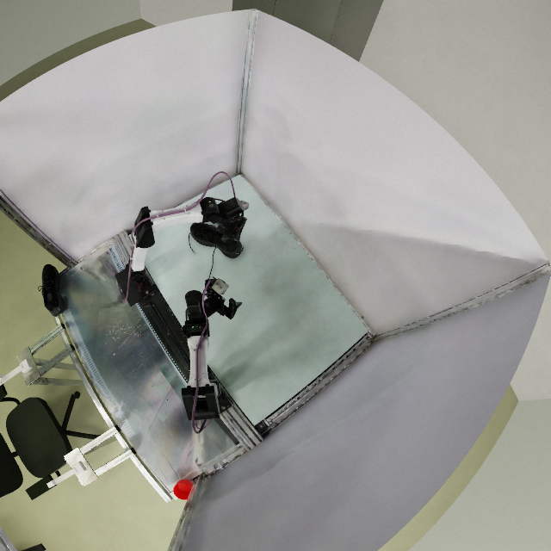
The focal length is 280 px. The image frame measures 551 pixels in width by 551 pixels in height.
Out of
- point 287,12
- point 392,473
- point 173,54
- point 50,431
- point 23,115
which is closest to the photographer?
point 392,473

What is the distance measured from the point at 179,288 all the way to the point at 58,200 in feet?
2.23

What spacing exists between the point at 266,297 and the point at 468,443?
1064mm

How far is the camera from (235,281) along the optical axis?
1.29 metres

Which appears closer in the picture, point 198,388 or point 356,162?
point 198,388

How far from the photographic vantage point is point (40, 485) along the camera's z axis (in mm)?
802

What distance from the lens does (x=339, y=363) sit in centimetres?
124.9

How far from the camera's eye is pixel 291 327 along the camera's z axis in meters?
1.25

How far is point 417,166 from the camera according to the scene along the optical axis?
0.65 meters

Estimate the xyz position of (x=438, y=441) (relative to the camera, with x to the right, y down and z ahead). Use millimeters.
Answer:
(269, 273, 348)

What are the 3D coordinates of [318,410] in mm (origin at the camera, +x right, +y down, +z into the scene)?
(164, 518, 980)

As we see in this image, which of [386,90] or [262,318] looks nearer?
[386,90]

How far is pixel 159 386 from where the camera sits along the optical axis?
1.06 m

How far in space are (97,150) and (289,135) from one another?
0.75m

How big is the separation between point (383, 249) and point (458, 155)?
47.8 centimetres

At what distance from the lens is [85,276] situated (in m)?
1.17

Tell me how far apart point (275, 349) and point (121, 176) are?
101.1 cm

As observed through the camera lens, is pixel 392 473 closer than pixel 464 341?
Yes

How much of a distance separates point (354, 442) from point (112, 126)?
1.23m

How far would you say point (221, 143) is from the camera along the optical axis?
4.133 feet

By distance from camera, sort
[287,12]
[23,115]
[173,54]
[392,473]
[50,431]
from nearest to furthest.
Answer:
[392,473] < [23,115] < [173,54] < [50,431] < [287,12]

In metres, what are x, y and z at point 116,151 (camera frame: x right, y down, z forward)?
(-0.618, -0.481, 0.891)

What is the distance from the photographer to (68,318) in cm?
108.6
